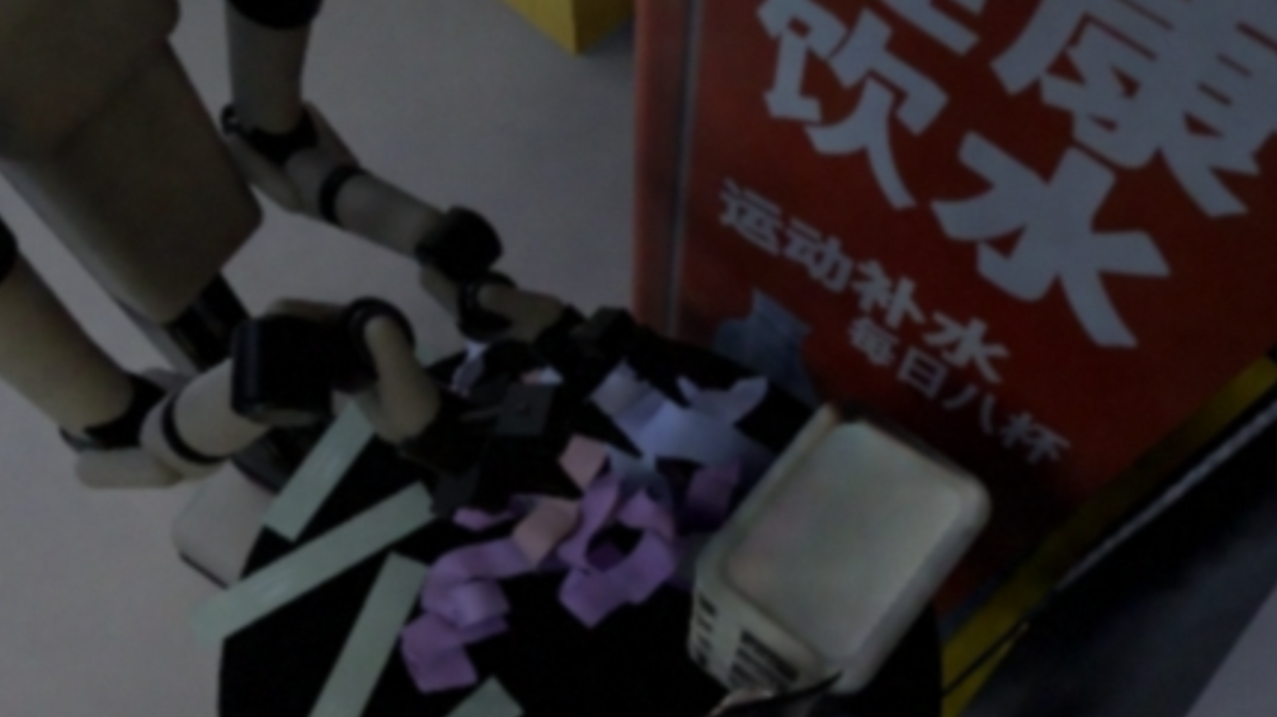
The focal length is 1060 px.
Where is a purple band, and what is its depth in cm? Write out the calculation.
Pixel: (591, 588)
Edge pixels: (566, 605), (687, 542)
Apparent span = sqrt((687 - 566)^2 + (605 - 542)^2) = 136 px
Actual span: about 14.9 cm
Depth = focal length * actual span / apparent span = 1060 * 14.9 / 136 = 116.1 cm
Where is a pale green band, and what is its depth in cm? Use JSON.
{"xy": [365, 647], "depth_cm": 115.6}
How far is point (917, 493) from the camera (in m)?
0.892
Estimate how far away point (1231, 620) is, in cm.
73.5
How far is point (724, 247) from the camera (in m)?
1.177
